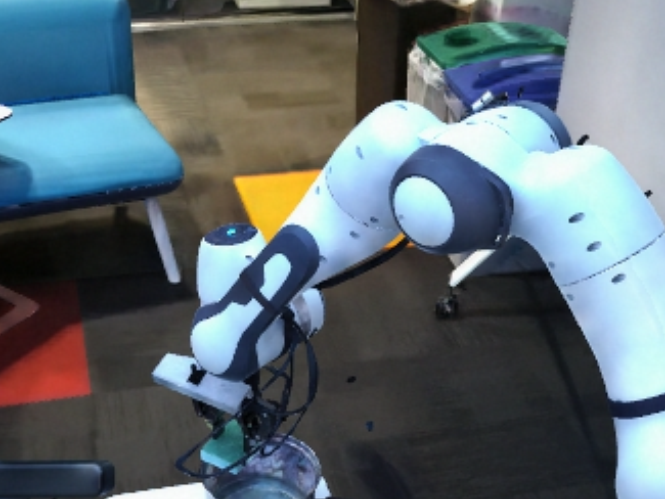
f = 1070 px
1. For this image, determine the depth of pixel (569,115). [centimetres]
305 cm.
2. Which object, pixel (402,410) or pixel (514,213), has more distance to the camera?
Pixel (402,410).
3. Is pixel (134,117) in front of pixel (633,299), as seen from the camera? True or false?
False.
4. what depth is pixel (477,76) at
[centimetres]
322 cm.
